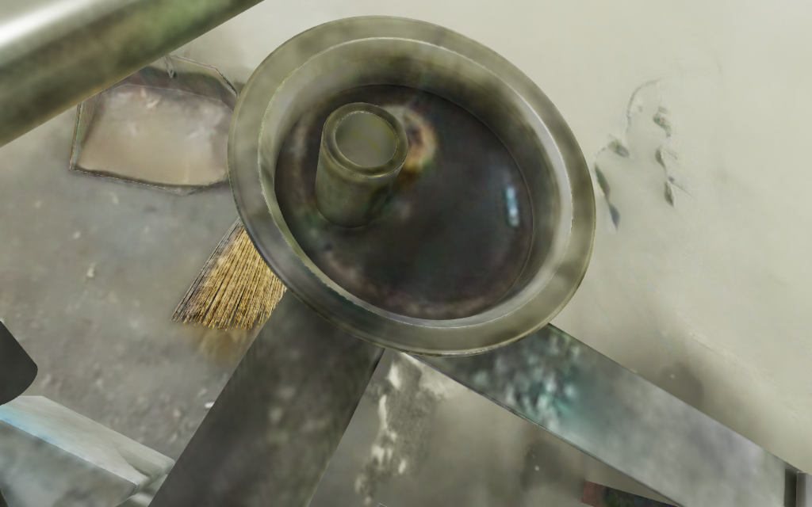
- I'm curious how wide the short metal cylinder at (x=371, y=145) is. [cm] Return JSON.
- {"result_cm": 2.6}
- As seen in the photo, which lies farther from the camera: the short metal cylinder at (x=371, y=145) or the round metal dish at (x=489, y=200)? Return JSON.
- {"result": "round metal dish"}
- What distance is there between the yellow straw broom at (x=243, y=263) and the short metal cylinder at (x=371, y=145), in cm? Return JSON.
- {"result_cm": 75.5}
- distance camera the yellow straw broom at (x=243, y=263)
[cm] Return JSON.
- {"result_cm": 82.4}
